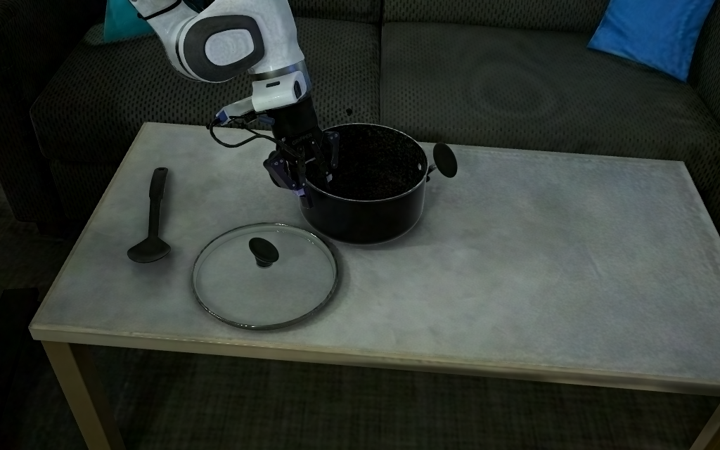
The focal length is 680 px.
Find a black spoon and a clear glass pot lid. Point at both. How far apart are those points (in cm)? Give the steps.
Black spoon: at (150, 252), depth ≈ 112.8 cm
Clear glass pot lid: at (231, 282), depth ≈ 104.6 cm
Difference across the image ≈ 15.7 cm
Depth difference = 112.8 - 104.6 = 8.2 cm
Distance = √(difference across the image² + depth difference²) = √(15.7² + 8.2²) = 17.7 cm
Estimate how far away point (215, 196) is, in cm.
124.7
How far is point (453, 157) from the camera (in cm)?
118.0
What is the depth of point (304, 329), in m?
1.022
